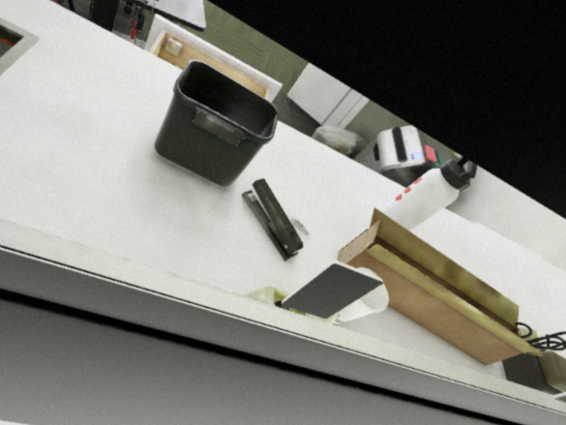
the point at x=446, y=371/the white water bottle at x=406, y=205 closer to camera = point at x=446, y=371
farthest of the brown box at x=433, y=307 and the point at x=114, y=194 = brown box at x=433, y=307
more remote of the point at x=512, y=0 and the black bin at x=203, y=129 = black bin at x=203, y=129
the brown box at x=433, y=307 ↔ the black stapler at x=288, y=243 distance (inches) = 13.6
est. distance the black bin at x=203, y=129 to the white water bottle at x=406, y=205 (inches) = 20.4
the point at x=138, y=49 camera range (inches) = 35.2
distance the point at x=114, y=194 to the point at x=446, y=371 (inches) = 25.9
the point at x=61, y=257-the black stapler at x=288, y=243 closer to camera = point at x=61, y=257
